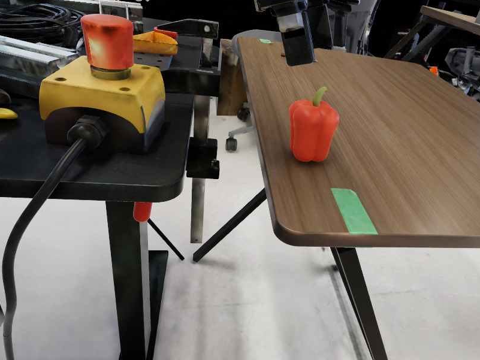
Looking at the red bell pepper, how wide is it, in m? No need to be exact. Approximately 0.05 m
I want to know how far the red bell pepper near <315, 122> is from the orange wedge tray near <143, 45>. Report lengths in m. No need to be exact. Approximately 0.32 m
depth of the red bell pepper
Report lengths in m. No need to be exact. Approximately 0.34 m
